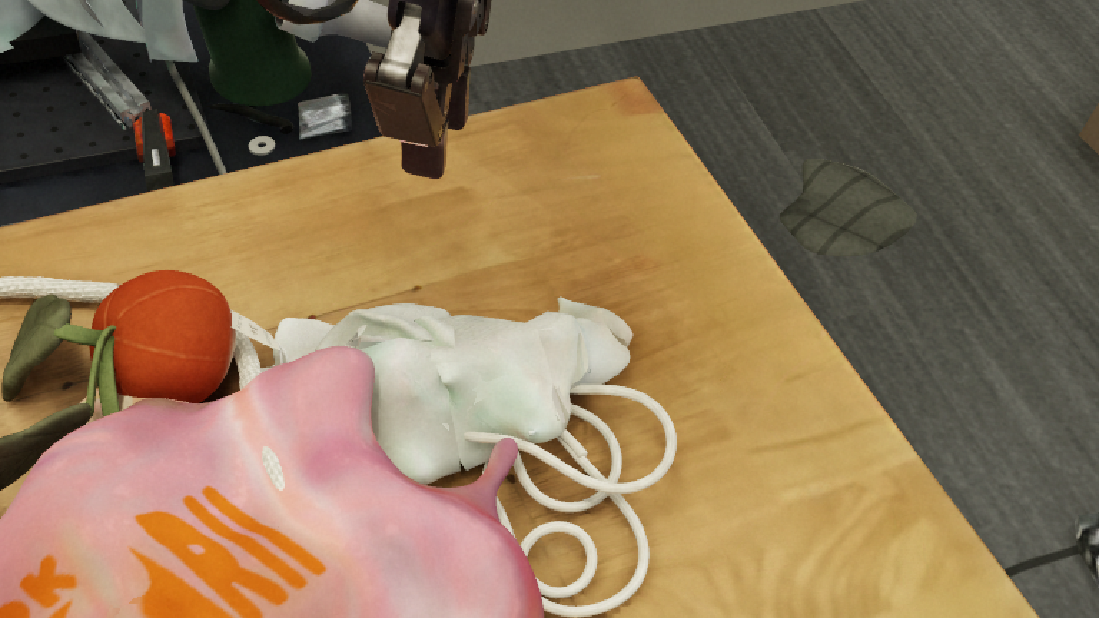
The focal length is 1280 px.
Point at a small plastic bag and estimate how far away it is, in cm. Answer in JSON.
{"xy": [335, 118], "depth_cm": 105.6}
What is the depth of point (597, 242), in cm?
84.2
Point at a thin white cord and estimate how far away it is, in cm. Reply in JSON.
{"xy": [657, 472], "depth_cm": 67.8}
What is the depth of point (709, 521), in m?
0.706
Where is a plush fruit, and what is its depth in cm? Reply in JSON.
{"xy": [139, 345], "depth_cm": 67.5}
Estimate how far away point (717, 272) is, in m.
0.831
